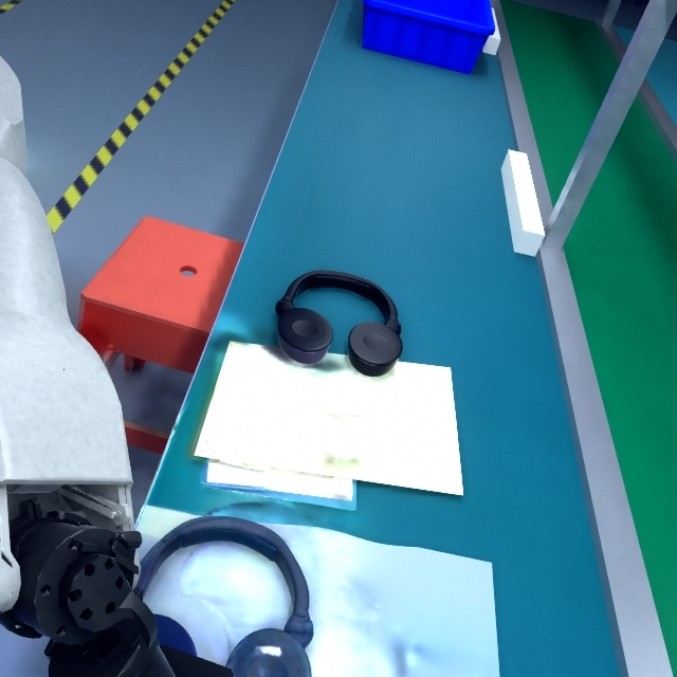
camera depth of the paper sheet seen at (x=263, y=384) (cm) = 82.4
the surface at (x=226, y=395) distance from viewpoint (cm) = 79.8
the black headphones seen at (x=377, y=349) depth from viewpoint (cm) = 87.5
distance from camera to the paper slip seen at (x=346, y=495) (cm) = 73.0
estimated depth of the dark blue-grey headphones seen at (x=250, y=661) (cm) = 56.2
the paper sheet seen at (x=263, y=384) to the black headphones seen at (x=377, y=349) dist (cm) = 14.8
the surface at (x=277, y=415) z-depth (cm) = 79.0
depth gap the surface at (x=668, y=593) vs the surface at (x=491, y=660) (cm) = 9.8
